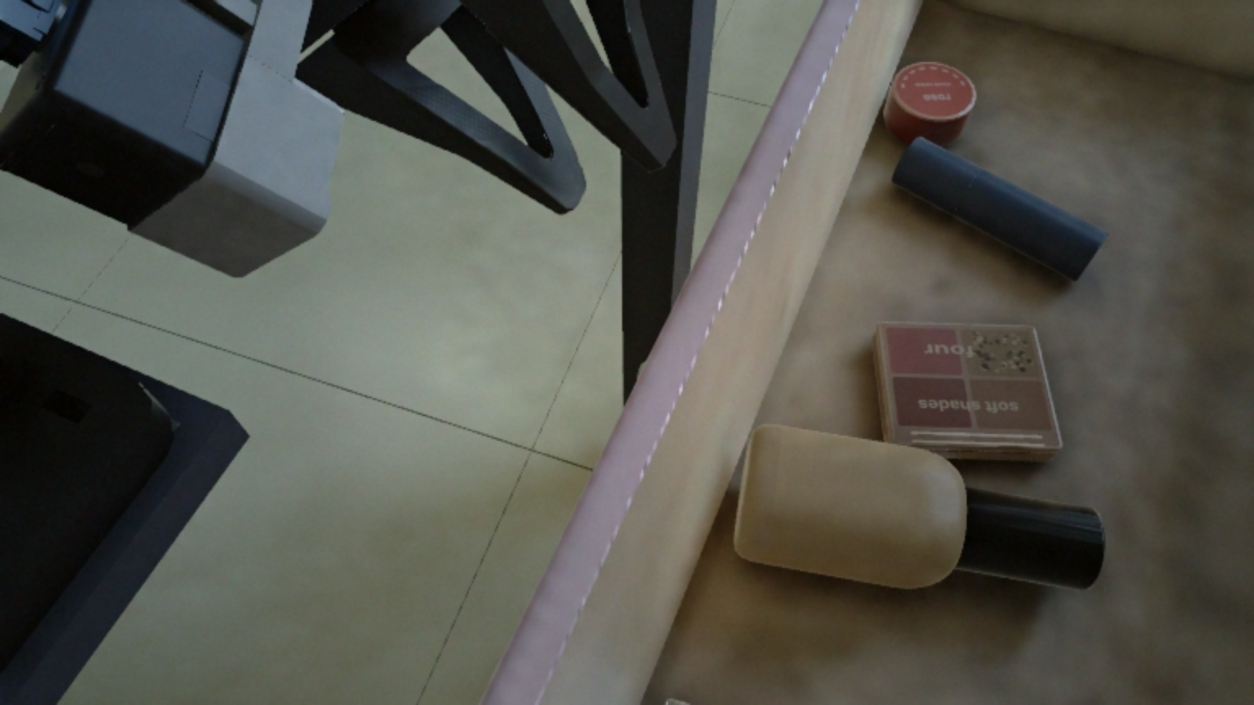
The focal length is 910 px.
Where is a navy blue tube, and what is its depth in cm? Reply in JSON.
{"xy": [942, 180], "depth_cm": 37.0}
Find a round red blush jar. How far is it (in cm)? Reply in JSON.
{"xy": [910, 136], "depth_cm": 40.0}
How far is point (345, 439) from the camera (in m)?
1.003
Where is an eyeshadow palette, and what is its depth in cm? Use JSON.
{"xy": [1004, 407], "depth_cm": 32.4}
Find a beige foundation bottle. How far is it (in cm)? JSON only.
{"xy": [830, 508], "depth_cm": 27.4}
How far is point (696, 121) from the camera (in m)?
0.572
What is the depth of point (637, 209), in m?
0.630
